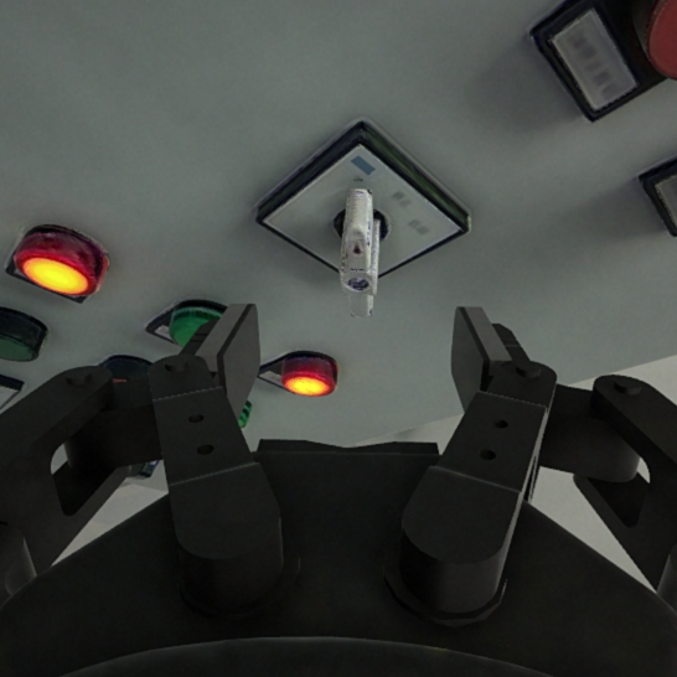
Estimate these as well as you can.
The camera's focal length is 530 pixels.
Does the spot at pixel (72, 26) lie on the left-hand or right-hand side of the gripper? Left.
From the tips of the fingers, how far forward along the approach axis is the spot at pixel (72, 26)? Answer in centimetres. 0.7 centimetres.
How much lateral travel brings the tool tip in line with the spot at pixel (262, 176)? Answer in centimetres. Left: 3.0 centimetres.
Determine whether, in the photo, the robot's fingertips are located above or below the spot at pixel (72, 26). Below.
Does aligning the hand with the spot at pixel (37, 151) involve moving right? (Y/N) N.
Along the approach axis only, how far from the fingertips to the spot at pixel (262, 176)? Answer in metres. 0.032 metres.
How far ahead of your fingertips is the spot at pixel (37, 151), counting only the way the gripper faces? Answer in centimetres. 3.2 centimetres.
